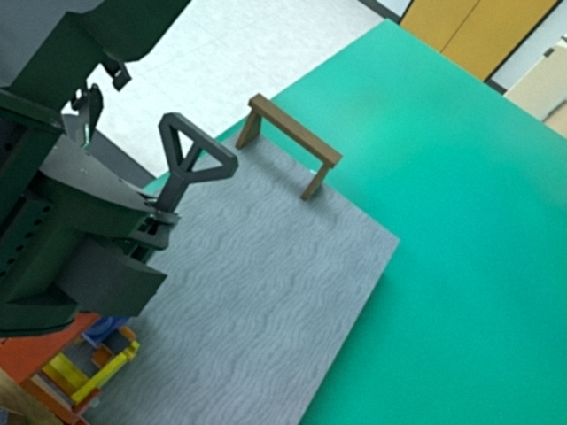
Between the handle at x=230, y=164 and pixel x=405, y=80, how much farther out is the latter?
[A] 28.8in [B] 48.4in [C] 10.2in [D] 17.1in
[A]
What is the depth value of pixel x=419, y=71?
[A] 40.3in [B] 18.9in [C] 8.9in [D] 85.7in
[A]
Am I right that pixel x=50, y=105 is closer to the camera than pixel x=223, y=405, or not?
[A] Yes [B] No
[A]
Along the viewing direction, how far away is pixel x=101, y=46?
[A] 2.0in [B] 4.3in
[B]
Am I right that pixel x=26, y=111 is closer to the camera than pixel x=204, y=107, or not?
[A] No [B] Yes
[B]
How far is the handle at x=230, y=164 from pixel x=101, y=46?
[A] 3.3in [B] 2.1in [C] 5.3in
[C]
